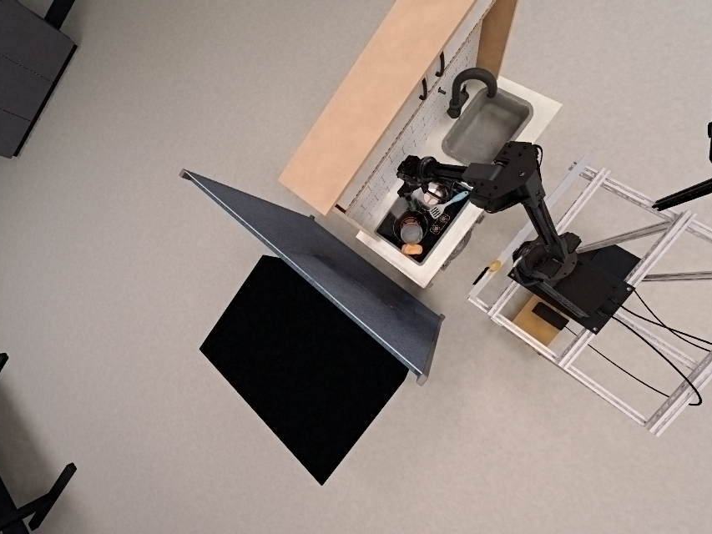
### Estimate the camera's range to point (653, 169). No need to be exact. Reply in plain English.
In camera coordinates, point (653, 169) has a depth of 109 centimetres.

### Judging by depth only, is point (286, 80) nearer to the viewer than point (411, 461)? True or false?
False

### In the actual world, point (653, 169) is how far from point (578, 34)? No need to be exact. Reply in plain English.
A string stretched from point (653, 169) to point (578, 34) would measure 82 centimetres.

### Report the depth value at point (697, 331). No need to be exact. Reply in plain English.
Seen from the camera, point (697, 331) lies at a depth of 100 centimetres.

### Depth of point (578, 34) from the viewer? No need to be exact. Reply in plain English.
Point (578, 34) lies at roughly 124 centimetres from the camera.

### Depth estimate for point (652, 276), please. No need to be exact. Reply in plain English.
From the lens, point (652, 276) is about 81 centimetres away.

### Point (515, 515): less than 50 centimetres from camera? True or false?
False

